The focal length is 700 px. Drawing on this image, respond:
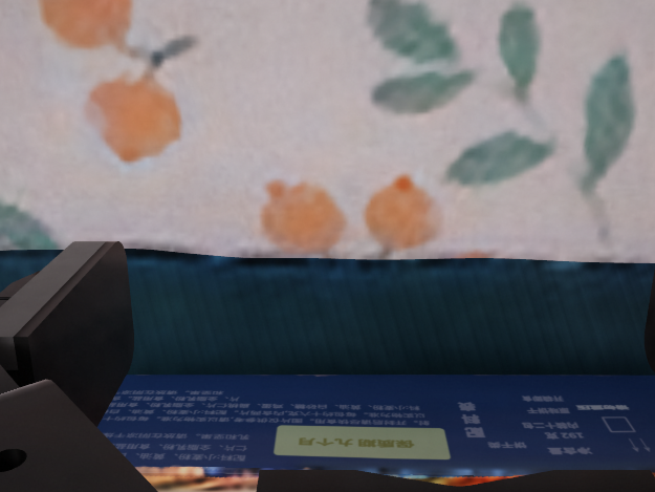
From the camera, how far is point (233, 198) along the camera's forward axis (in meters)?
0.196

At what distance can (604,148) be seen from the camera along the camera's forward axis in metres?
0.191

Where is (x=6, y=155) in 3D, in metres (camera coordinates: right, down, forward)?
(-0.089, -0.025, 0.194)

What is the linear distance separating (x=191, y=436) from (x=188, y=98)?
0.292 feet

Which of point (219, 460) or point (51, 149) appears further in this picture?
point (51, 149)

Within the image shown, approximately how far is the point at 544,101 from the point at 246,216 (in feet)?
0.286

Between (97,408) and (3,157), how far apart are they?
0.121m

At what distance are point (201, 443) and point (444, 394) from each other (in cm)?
7.0

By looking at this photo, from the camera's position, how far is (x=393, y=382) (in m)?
0.206

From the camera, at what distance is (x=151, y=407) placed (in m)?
0.193

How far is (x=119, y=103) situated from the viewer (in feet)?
0.619

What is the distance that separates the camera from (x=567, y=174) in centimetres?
19.3

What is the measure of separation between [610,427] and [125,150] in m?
0.150

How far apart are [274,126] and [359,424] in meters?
0.083

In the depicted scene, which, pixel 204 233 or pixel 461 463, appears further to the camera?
pixel 204 233

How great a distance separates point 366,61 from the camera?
18.4 centimetres

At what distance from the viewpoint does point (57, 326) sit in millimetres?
84

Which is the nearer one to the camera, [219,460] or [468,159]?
[219,460]

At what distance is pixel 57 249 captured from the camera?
0.661ft

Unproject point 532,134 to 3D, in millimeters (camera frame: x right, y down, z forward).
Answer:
(56, -30, 190)

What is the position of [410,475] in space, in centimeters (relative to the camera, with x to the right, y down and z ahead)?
(2.0, 5.5, 16.7)
